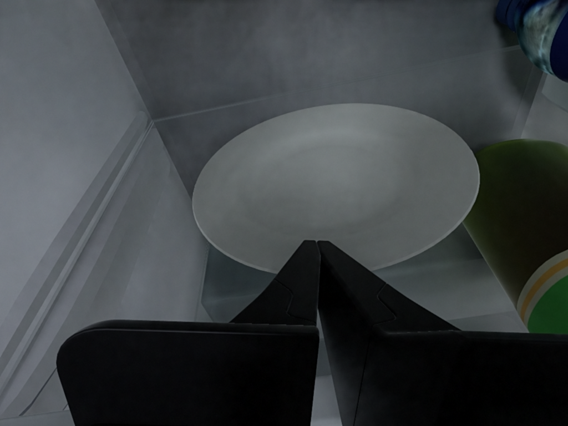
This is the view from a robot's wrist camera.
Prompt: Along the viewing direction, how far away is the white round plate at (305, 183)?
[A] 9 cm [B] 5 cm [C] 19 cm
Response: C

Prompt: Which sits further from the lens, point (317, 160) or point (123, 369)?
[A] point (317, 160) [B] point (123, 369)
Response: A

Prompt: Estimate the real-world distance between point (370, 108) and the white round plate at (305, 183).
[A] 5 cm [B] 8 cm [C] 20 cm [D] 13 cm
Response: B

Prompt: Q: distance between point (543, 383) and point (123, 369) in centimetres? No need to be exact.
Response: 5 cm

